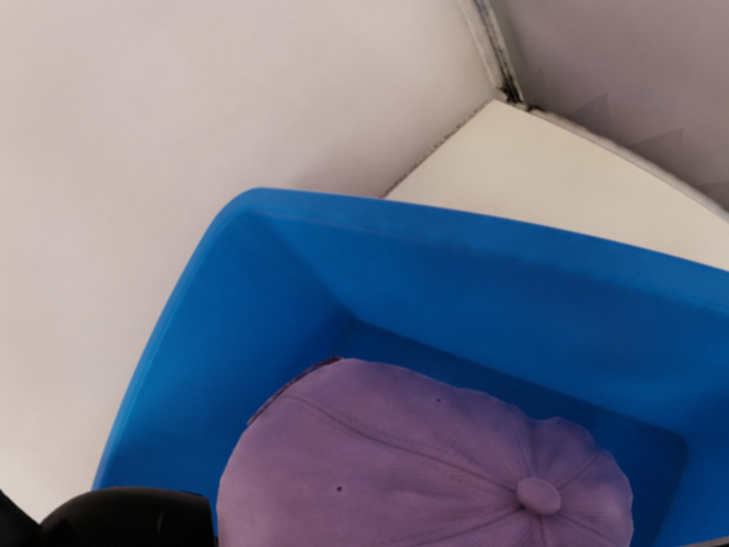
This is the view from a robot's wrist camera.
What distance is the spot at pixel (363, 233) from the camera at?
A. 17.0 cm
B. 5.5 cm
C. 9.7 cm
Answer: A
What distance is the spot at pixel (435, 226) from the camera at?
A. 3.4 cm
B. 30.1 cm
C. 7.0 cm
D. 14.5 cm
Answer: D
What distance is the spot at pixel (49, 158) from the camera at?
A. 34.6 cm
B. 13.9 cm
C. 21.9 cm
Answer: C
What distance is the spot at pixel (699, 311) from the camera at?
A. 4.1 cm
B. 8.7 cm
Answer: B
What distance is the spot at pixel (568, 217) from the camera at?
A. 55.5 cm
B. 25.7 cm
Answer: B
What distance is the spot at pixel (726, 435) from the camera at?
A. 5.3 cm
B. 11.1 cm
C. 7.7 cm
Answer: B
